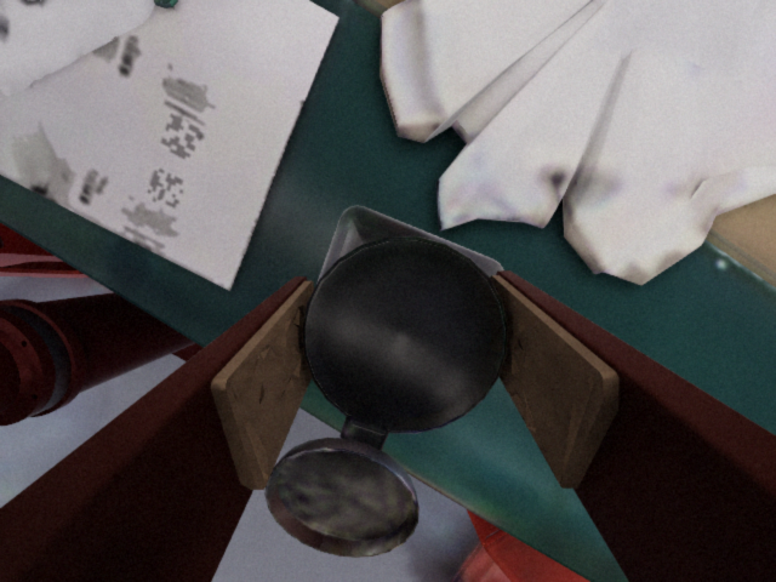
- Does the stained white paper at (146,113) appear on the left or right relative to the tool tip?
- Left
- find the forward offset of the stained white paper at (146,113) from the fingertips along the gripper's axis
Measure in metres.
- 0.137 metres
